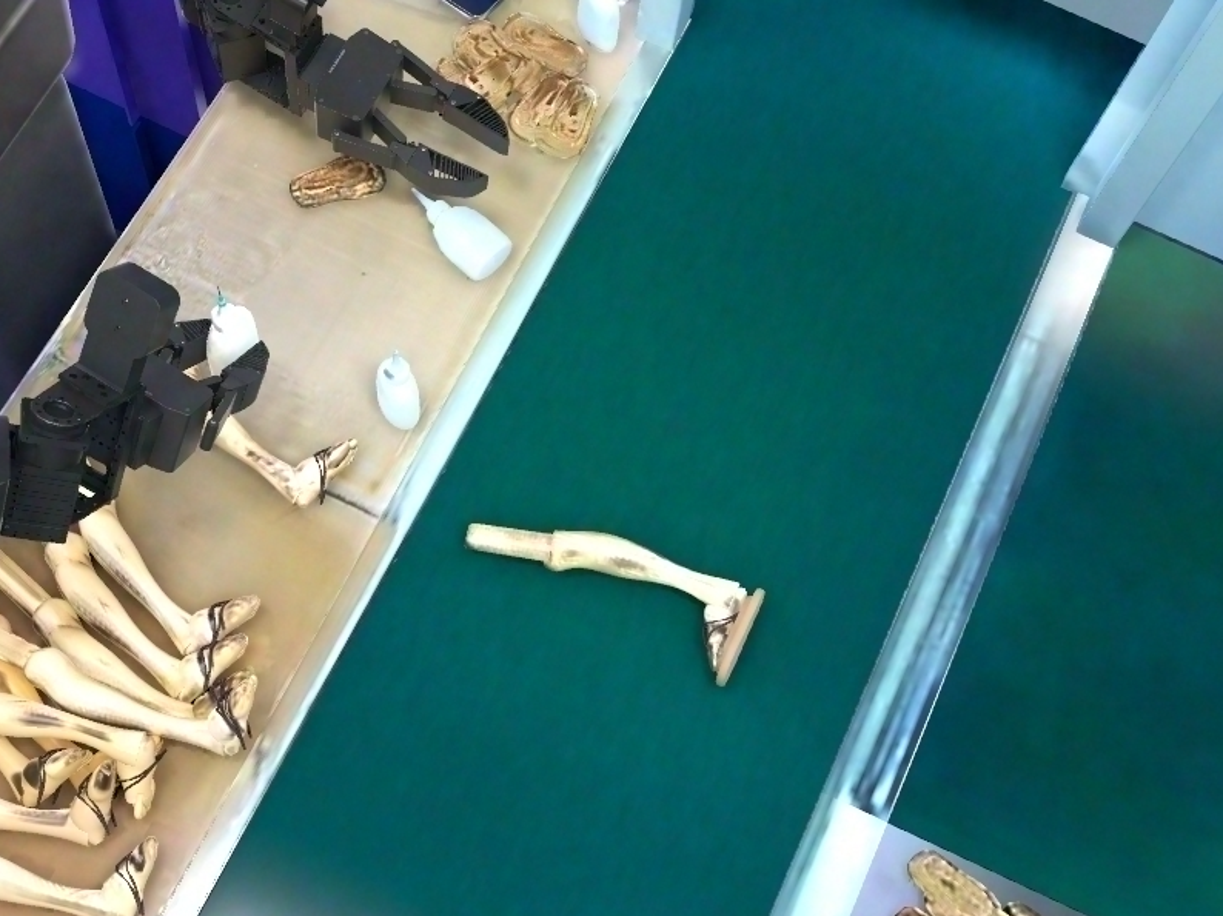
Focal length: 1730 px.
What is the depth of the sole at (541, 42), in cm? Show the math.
Physical size ≈ 8.4 cm
Edge pixels: (508, 19), (581, 70)
Size in pixels = √((581 − 508)² + (70 − 19)²) = 89 px
Distance = focal length × physical size / size in pixels = 1730 × 8.4 / 89 = 163.3 cm
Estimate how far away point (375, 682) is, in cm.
137.0
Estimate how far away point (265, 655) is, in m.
1.366
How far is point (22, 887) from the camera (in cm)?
126.0
